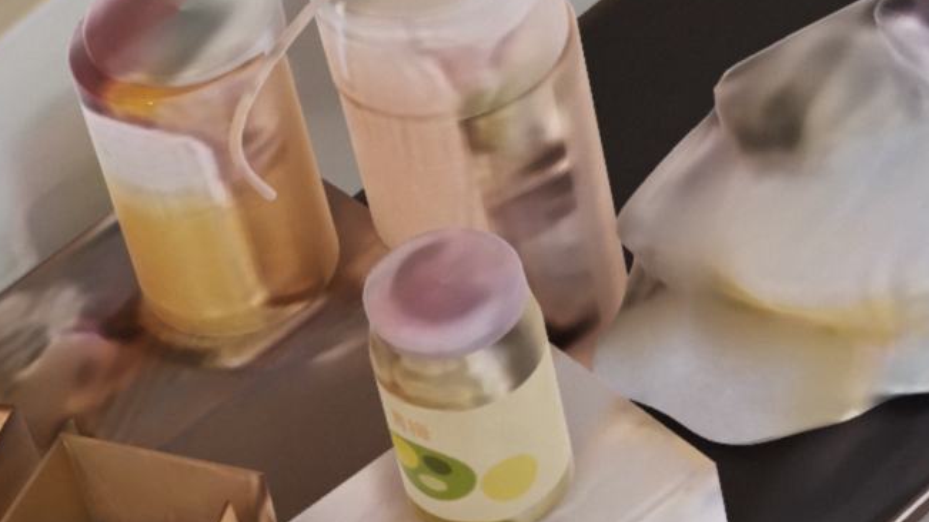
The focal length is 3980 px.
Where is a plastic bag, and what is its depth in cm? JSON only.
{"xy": [839, 218], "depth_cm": 173.0}
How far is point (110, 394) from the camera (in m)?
1.708
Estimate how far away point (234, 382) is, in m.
1.699
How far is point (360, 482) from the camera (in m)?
1.672
